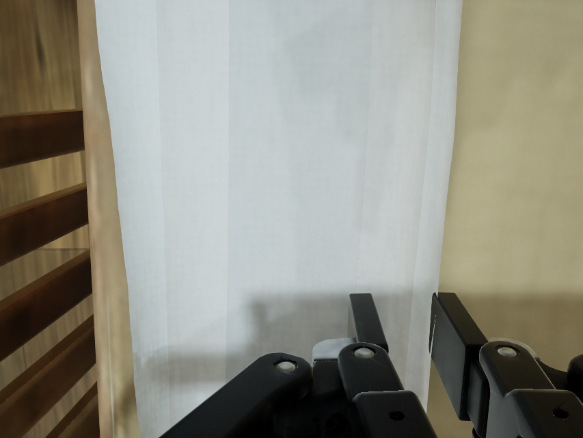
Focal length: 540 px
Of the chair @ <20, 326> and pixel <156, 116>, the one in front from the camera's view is pixel <156, 116>.
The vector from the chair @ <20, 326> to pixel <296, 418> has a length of 202 mm.
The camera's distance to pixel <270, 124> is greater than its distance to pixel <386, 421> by 94 mm.
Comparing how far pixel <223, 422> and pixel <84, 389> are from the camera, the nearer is pixel <223, 422>.
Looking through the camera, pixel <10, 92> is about 941 mm away.
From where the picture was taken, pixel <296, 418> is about 117 mm away.
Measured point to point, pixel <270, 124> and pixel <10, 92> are 913 mm apart.
